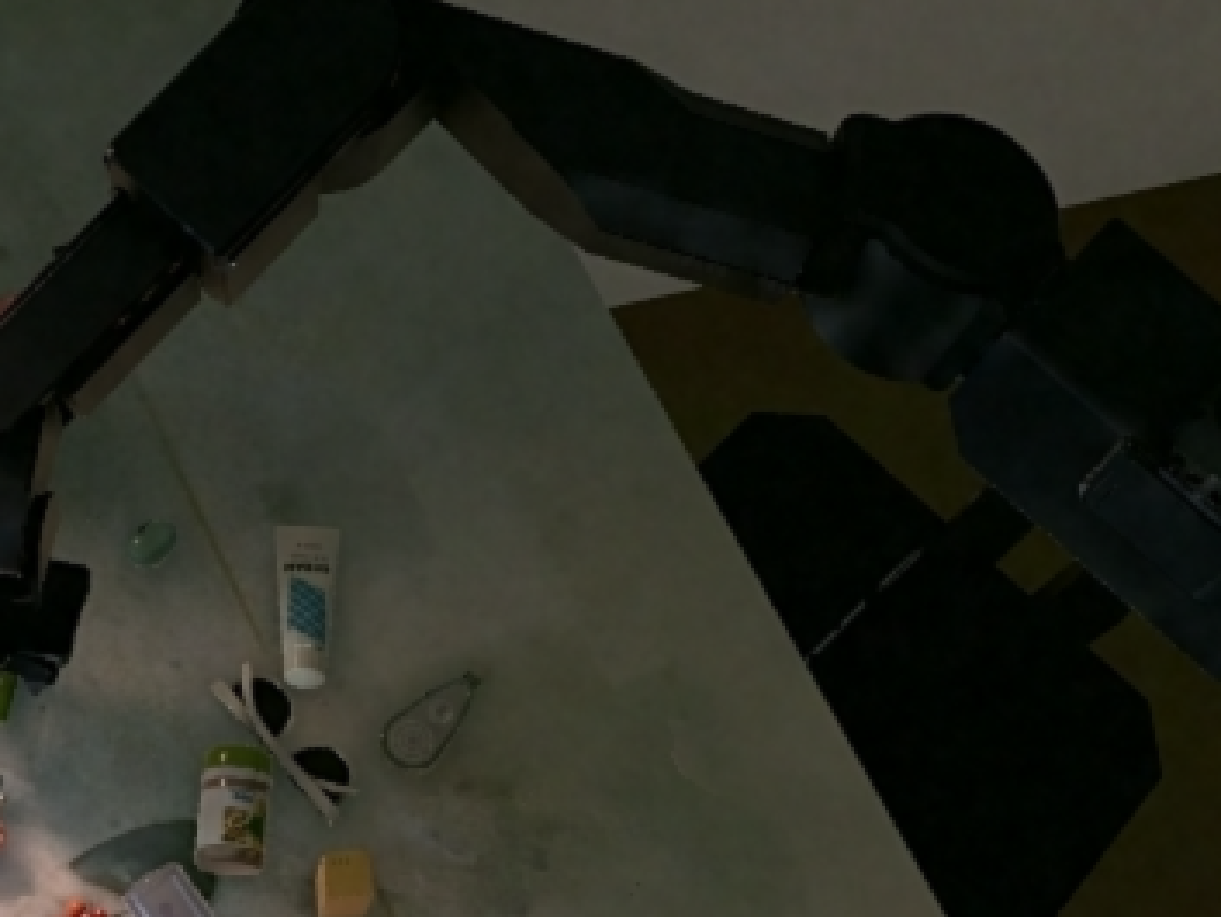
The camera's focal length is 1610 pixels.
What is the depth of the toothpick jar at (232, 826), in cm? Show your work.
Physical size ≈ 6.6 cm
Edges: (228, 874), (237, 768)
Size in the image = √((237 - 228)² + (874 - 768)²) = 106 px
Depth = focal length · physical size / size in the image = 1610 · 6.6 / 106 = 100.2 cm
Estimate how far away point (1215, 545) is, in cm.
80.9
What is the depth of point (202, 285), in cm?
92.6
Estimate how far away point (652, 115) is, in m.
0.895
